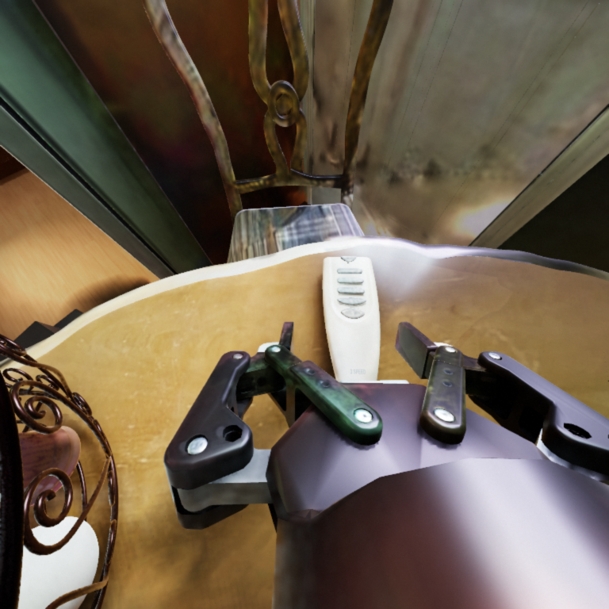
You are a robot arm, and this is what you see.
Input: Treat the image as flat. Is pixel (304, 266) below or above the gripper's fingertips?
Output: In the image, pixel (304, 266) is above the gripper's fingertips.
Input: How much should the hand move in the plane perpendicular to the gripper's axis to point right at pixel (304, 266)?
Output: That's 30 millimetres left and 33 millimetres up.
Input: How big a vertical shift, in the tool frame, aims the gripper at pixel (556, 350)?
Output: Jog 32 millimetres down.
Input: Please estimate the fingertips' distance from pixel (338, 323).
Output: 19 millimetres from the fingertips.
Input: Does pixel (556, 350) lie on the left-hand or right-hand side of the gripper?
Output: Right, that's it.
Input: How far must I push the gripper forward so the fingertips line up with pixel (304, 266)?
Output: 88 millimetres.
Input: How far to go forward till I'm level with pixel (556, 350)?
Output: Estimated 19 millimetres.
